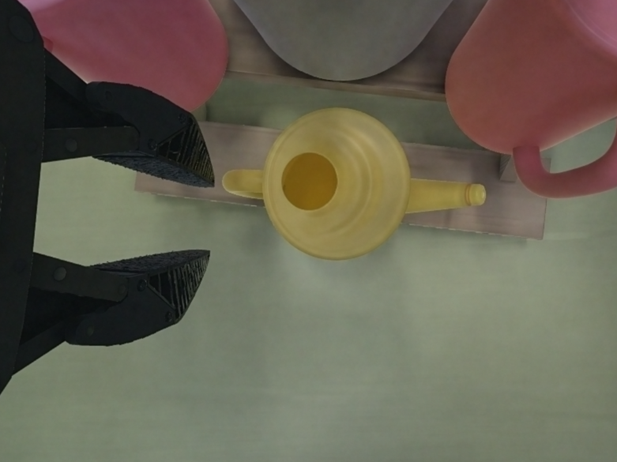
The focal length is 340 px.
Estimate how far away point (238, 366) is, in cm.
37.3
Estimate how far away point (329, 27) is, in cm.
14.9
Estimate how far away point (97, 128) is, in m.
0.10
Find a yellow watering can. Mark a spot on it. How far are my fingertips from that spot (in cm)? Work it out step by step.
Where the fingertips would meet: at (205, 218), depth: about 19.7 cm
Yellow watering can: at (362, 178), depth: about 21.5 cm
Forward = object depth - fingertip depth = 21.5 - 19.7 = 1.8 cm
Right of the fingertips: about 9.4 cm
Down from the fingertips: about -2.5 cm
Distance = sqrt(forward^2 + right^2 + down^2) = sqrt(1.8^2 + 9.4^2 + (-2.5)^2) = 9.9 cm
